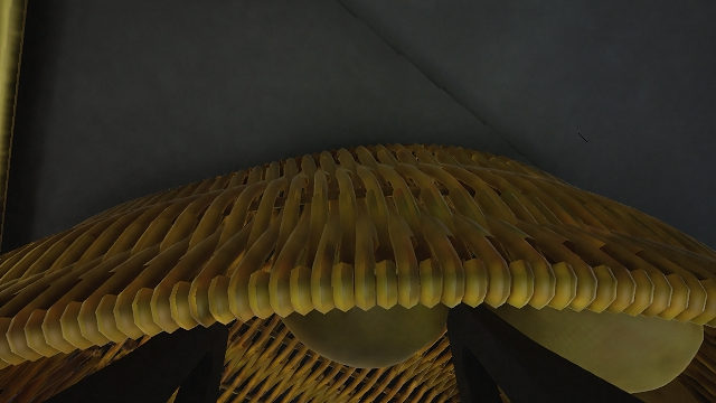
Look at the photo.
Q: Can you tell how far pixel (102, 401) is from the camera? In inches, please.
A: 2.5in
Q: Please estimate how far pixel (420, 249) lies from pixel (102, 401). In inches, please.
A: 2.1in
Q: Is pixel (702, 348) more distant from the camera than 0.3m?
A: no
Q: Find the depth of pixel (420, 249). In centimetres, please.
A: 6.5cm
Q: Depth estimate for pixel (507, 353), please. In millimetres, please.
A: 78mm
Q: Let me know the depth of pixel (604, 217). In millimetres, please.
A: 81mm
